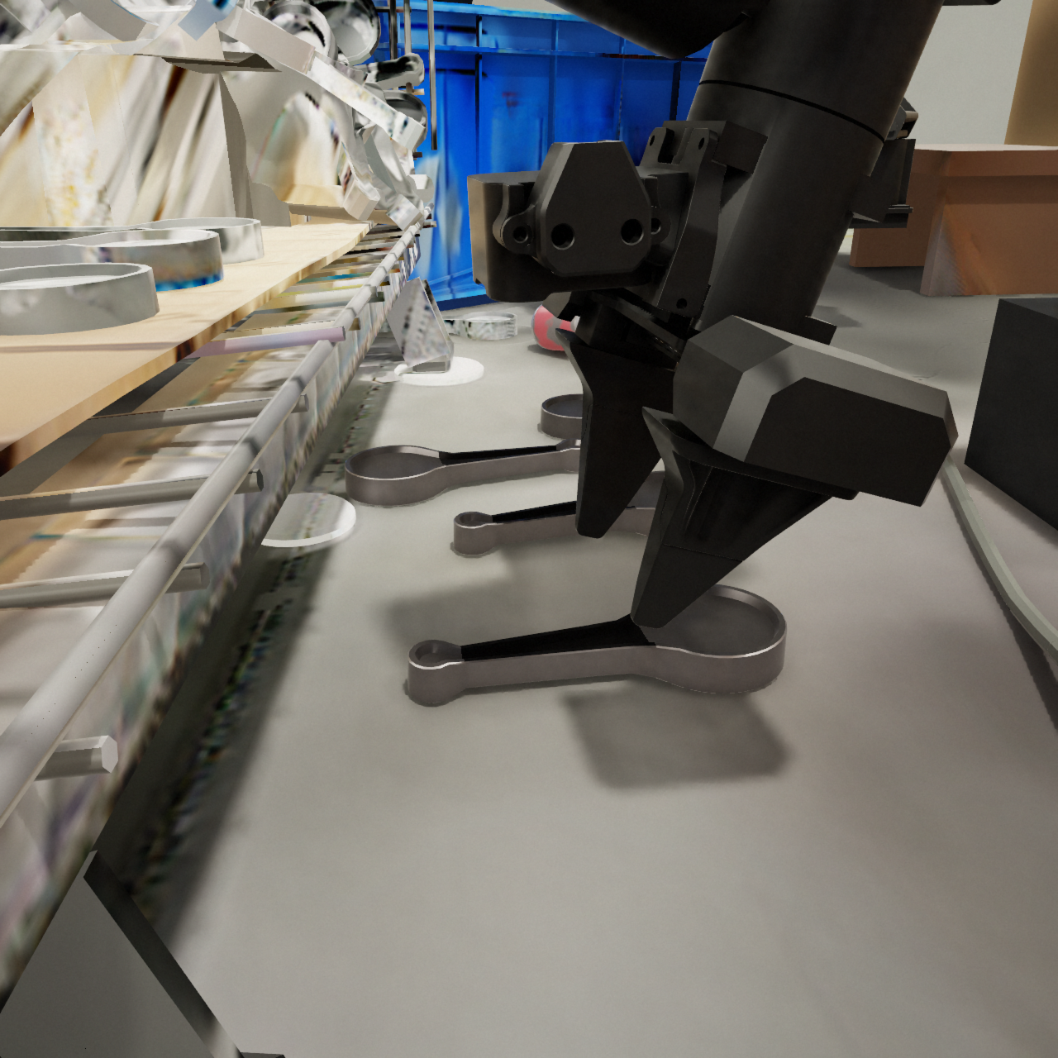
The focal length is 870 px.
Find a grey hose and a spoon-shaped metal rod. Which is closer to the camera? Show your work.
Grey hose: pixel (983, 541), depth ≈ 40.8 cm
Spoon-shaped metal rod: pixel (748, 652), depth ≈ 31.0 cm
Depths: 31.0 < 40.8
Closer: spoon-shaped metal rod
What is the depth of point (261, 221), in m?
0.552
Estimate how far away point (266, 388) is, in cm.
28.7
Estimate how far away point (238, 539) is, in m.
0.221
